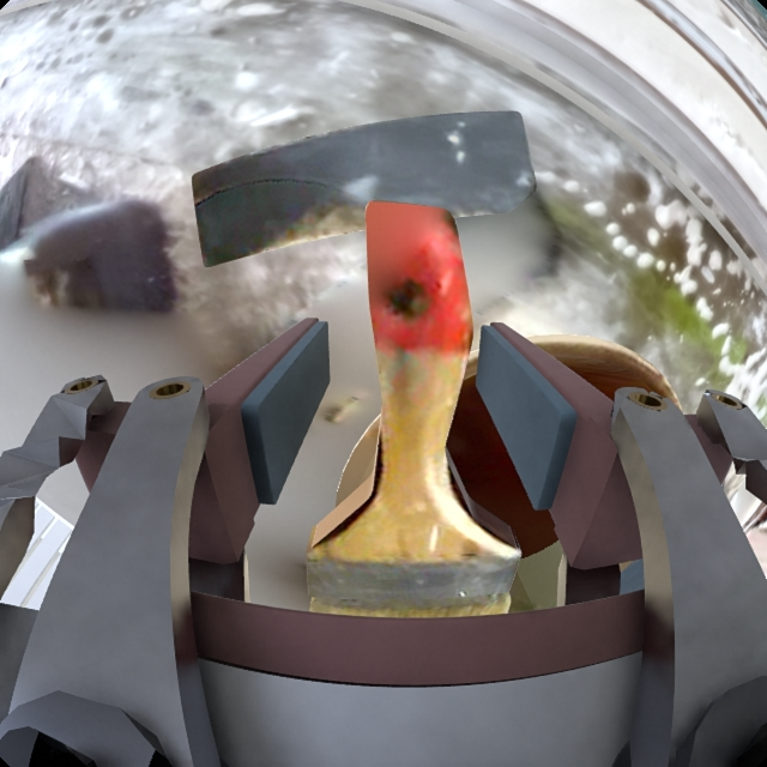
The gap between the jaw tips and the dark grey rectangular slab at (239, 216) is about 100 mm.
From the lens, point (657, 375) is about 121 mm away.
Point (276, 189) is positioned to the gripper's left.
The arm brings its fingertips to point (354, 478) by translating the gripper 18 mm left, 55 mm down and 11 mm forward.
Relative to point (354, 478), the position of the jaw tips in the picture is higher.
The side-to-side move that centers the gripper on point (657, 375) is 104 mm right.
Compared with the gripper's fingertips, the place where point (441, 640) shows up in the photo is lower.
